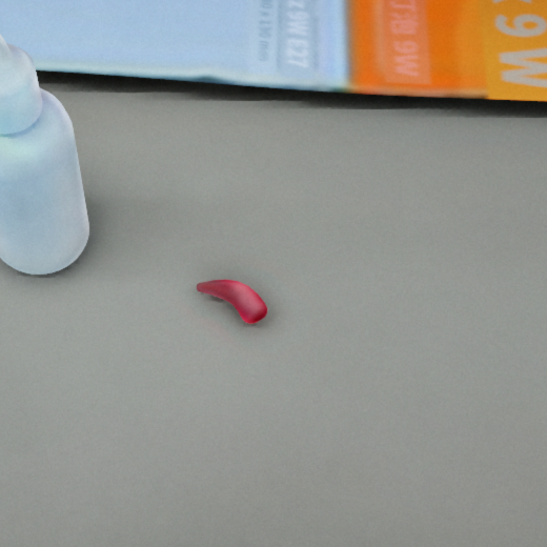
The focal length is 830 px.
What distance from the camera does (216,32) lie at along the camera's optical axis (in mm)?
314

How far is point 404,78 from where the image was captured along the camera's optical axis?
1.020ft

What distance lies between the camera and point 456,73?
0.314 m

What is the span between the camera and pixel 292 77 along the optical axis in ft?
1.006

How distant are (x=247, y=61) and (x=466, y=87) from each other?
7.8 cm

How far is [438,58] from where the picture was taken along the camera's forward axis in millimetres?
317

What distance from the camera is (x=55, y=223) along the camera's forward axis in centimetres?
24.6

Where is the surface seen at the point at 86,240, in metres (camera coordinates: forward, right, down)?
(0.271, -0.062, -0.011)

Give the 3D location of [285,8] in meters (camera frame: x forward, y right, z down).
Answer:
(0.323, 0.003, -0.098)

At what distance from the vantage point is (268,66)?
308 mm

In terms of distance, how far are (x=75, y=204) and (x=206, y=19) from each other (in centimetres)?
10.5

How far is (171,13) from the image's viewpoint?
1.039 feet
